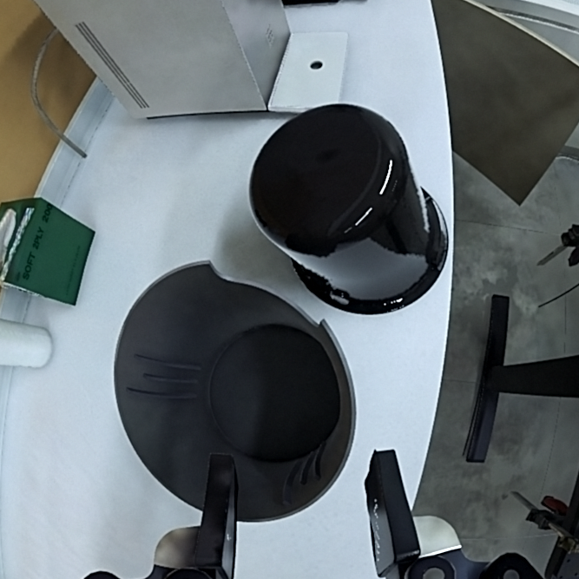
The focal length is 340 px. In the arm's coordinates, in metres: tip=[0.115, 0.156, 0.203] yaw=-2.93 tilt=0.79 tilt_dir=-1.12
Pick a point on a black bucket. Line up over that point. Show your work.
Black bucket: pixel (370, 249)
Spot straight below the gripper: (342, 404)
Gap right in the picture: about 0.030 m
Gap up in the picture: about 0.114 m
Picture right, in the arm's axes = (cos(yaw), sin(yaw)) = (cos(-2.93), sin(-2.93)) = (-0.978, -0.210)
Picture up, in the arm's axes = (-sin(yaw), cos(yaw)) = (0.210, -0.978)
Move = gap right * picture right + gap up * picture up = 0.030 * (-0.978, -0.210) + 0.114 * (0.210, -0.978) = (-0.005, -0.118) m
New position = tip + move = (0.115, 0.156) + (-0.005, -0.118) = (0.110, 0.038) m
Distance to move = sqrt((-0.005)^2 + (-0.118)^2) = 0.118 m
Already lined up (within 0.02 m)? 0.118 >= 0.02, so no
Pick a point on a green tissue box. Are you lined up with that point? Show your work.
Green tissue box: pixel (62, 252)
Spot straight below the gripper: (342, 404)
Gap right in the picture: about -0.352 m
Gap up in the picture: about 0.170 m
Picture right, in the arm's axes = (cos(yaw), sin(yaw)) = (cos(-2.93), sin(-2.93)) = (-0.978, -0.210)
Picture up, in the arm's axes = (-sin(yaw), cos(yaw)) = (0.210, -0.978)
Move = gap right * picture right + gap up * picture up = -0.352 * (-0.978, -0.210) + 0.170 * (0.210, -0.978) = (0.380, -0.092) m
New position = tip + move = (0.115, 0.156) + (0.380, -0.092) = (0.495, 0.064) m
Distance to move = sqrt(0.380^2 + (-0.092)^2) = 0.391 m
Lined up (within 0.02 m)? 0.391 >= 0.02, so no
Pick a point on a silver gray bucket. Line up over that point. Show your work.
Silver gray bucket: pixel (187, 358)
Spot straight below the gripper: (342, 404)
Gap right in the picture: about -0.134 m
Gap up in the picture: about 0.042 m
Picture right, in the arm's axes = (cos(yaw), sin(yaw)) = (cos(-2.93), sin(-2.93)) = (-0.978, -0.210)
Picture up, in the arm's axes = (-sin(yaw), cos(yaw)) = (0.210, -0.978)
Move = gap right * picture right + gap up * picture up = -0.134 * (-0.978, -0.210) + 0.042 * (0.210, -0.978) = (0.140, -0.013) m
New position = tip + move = (0.115, 0.156) + (0.140, -0.013) = (0.255, 0.143) m
Distance to move = sqrt(0.140^2 + (-0.013)^2) = 0.141 m
Already lined up (within 0.02 m)? 0.141 >= 0.02, so no
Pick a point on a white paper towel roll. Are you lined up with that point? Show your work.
White paper towel roll: pixel (9, 338)
Spot straight below the gripper: (342, 404)
Gap right in the picture: about -0.402 m
Gap up in the picture: about 0.043 m
Picture right, in the arm's axes = (cos(yaw), sin(yaw)) = (cos(-2.93), sin(-2.93)) = (-0.978, -0.210)
Picture up, in the arm's axes = (-sin(yaw), cos(yaw)) = (0.210, -0.978)
Move = gap right * picture right + gap up * picture up = -0.402 * (-0.978, -0.210) + 0.043 * (0.210, -0.978) = (0.402, 0.042) m
New position = tip + move = (0.115, 0.156) + (0.402, 0.042) = (0.517, 0.198) m
Distance to move = sqrt(0.402^2 + 0.042^2) = 0.404 m
Lined up (within 0.02 m)? 0.404 >= 0.02, so no
